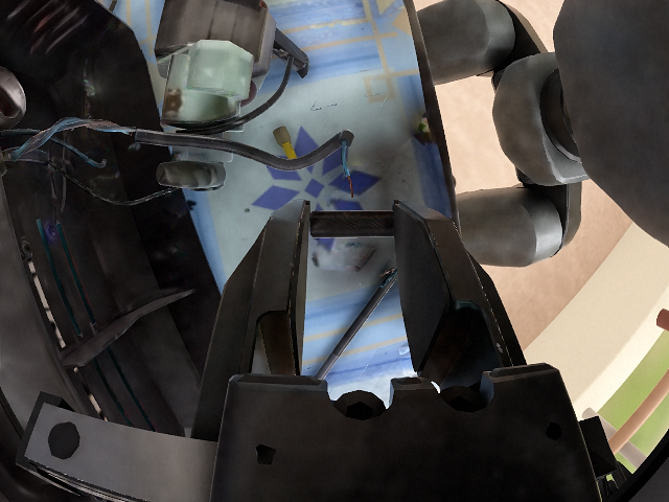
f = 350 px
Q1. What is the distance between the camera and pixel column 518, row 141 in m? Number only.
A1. 0.298

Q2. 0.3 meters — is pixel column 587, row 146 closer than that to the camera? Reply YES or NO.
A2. YES

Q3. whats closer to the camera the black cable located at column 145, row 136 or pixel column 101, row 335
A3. black cable located at column 145, row 136

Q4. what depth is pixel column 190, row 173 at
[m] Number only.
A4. 0.162

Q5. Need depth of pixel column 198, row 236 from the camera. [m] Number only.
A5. 0.229

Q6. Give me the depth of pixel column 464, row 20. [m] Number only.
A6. 0.289

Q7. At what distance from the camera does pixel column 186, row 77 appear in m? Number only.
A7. 0.145

